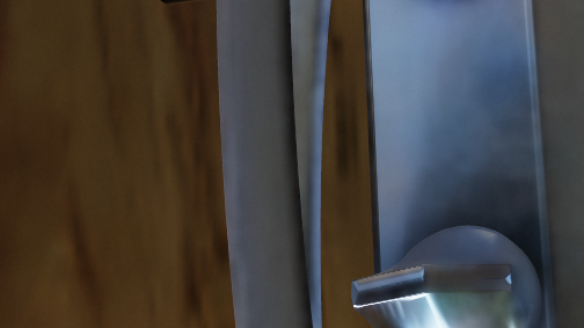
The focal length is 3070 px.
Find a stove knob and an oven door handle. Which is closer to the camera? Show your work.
Stove knob: pixel (443, 299), depth: about 83.9 cm
Oven door handle: pixel (245, 67), depth: about 98.0 cm
Compare the depths: 83.9 < 98.0
Answer: stove knob
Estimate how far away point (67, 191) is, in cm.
186.8
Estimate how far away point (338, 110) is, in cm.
189.3
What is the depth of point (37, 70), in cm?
190.6
